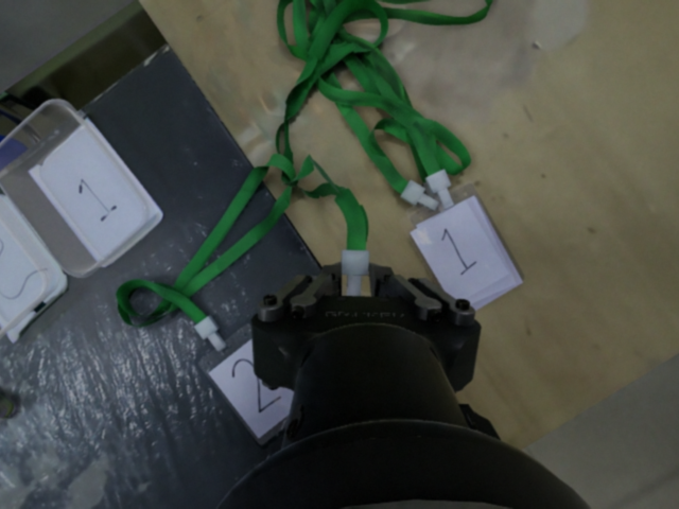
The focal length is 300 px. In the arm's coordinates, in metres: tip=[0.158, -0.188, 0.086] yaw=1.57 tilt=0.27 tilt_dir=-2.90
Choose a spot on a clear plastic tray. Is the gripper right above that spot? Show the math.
Clear plastic tray: at (75, 195)
Spot straight below the gripper: (356, 260)
Error right in the picture ≈ -0.329 m
Error up in the picture ≈ 0.069 m
Picture right, in the arm's axes = (cos(yaw), sin(yaw)) = (cos(1.57), sin(1.57)) = (0.001, 1.000)
Picture up, in the arm's axes = (-sin(yaw), cos(yaw)) = (-1.000, 0.001)
Move = error right × picture right + error up × picture up = -0.329 × (0.001, 1.000) + 0.069 × (-1.000, 0.001) = (-0.069, -0.329) m
Goal = tip + move = (0.158, -0.188) + (-0.069, -0.329) = (0.089, -0.517) m
Distance to move = √((-0.069)² + (-0.329)²) = 0.336 m
Lined up (within 0.02 m)? 0.336 ≥ 0.02, so no
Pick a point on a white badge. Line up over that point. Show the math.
White badge: at (469, 252)
Spot straight below the gripper: (356, 260)
Error right in the picture ≈ 0.121 m
Error up in the picture ≈ 0.011 m
Picture right, in the arm's axes = (cos(yaw), sin(yaw)) = (cos(1.57), sin(1.57)) = (0.001, 1.000)
Picture up, in the arm's axes = (-sin(yaw), cos(yaw)) = (-1.000, 0.001)
Move = error right × picture right + error up × picture up = 0.121 × (0.001, 1.000) + 0.011 × (-1.000, 0.001) = (-0.011, 0.121) m
Goal = tip + move = (0.158, -0.188) + (-0.011, 0.121) = (0.147, -0.067) m
Distance to move = √((-0.011)² + 0.121²) = 0.121 m
Lined up before moving (within 0.02 m)? 0.121 ≥ 0.02, so no
